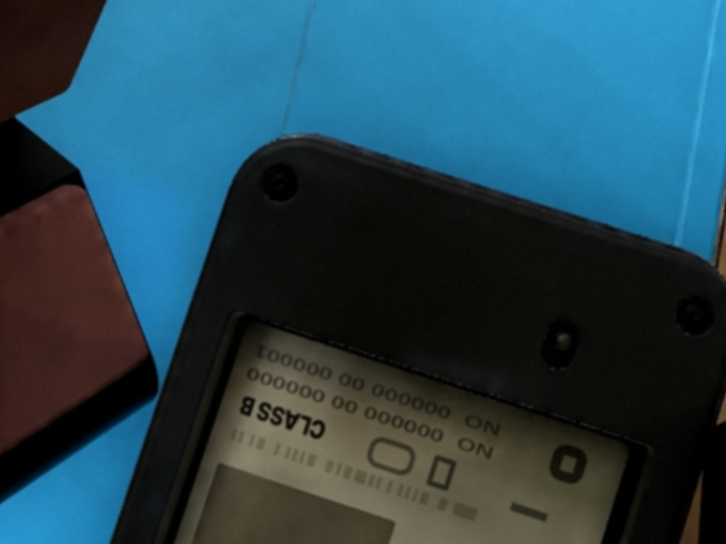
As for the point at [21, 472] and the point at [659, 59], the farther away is the point at [659, 59].
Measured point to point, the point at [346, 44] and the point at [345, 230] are 60mm apart.
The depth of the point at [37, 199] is 118mm.
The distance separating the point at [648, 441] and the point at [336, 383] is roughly 30mm.
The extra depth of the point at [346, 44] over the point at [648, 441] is 57mm.
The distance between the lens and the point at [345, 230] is 123mm.
